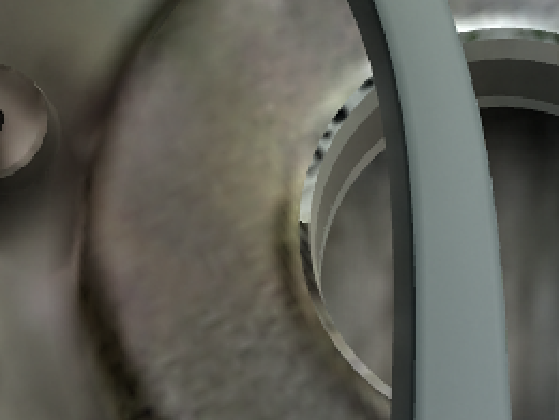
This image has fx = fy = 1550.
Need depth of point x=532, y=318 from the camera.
Maybe 18 centimetres.
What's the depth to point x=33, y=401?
About 15 centimetres.
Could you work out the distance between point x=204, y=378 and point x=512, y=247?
Roughly 5 centimetres.
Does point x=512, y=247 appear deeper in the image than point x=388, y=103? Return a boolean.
true
